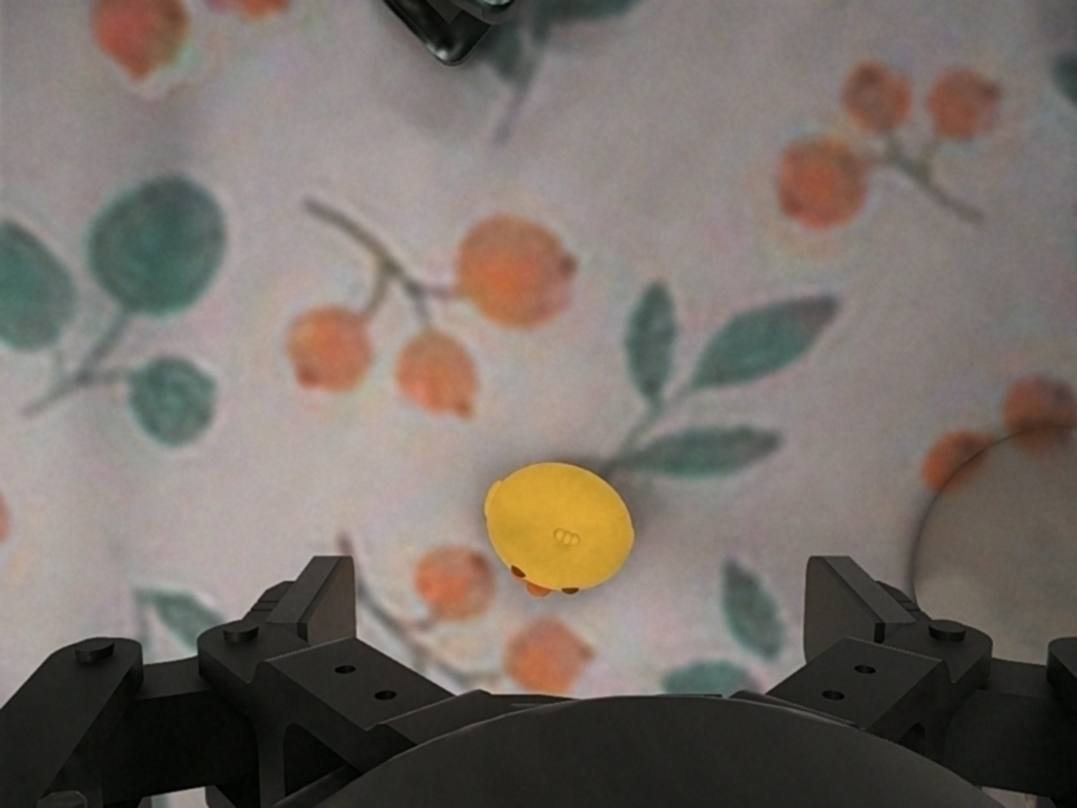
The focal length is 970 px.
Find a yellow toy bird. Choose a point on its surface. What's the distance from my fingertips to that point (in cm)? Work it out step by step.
Where the fingertips would meet: at (578, 595), depth ≈ 19.0 cm
Yellow toy bird: at (552, 518), depth ≈ 22.5 cm
Forward = object depth − fingertip depth = 22.5 − 19.0 = 3.5 cm
Right of the fingertips ≈ -0.5 cm
Down from the fingertips ≈ -1.1 cm
Total distance = √(forward² + right² + down²) = √(3.5² + (-0.5)² + (-1.1)²) = 3.7 cm
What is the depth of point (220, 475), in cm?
25.7
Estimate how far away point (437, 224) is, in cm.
24.8
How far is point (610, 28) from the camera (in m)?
0.241
